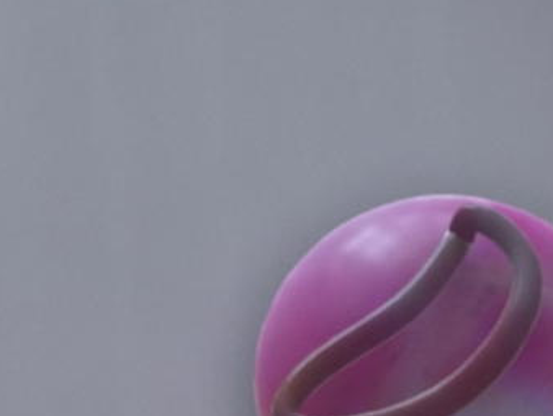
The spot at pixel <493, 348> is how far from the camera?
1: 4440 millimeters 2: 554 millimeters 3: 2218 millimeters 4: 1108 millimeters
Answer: 2
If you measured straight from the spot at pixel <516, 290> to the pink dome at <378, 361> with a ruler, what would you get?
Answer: 19 millimeters.
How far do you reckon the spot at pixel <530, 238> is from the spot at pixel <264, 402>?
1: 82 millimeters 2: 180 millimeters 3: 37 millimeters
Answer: 3
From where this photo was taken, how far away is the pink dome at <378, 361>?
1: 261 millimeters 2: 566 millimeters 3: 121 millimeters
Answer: 2
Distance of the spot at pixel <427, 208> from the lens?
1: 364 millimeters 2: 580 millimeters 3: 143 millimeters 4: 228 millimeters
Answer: 2
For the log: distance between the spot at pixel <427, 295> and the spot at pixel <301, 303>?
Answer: 20 millimeters.
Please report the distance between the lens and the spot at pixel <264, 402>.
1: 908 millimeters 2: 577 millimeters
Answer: 2
